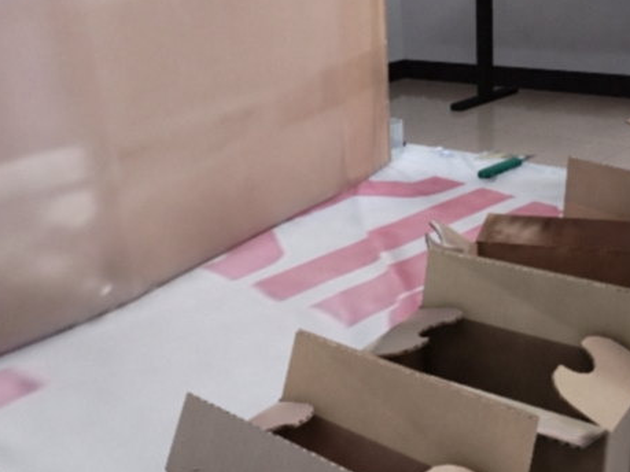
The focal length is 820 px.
Q1. Need to know the nearer one: the point at (504, 179) or the point at (190, 126).
A1. The point at (190, 126)

Q2. I'd like the distance from the camera to the point at (43, 469). Answer in metres.
A2. 0.81 m

Q3. What's the depth to the point at (494, 360)? Answer in metres.
A3. 0.69 m

Q4. Along the viewing direction, how far away is the brown cardboard sheet @ (231, 76)? Answer in metres.
A4. 1.26 m

Q5. I need to know: is the point at (356, 236) over 0.8 m from the camera?
A5. Yes

Q6. If I'm looking through this camera, how far away is the point at (43, 464)? Answer in metres.
A6. 0.82 m

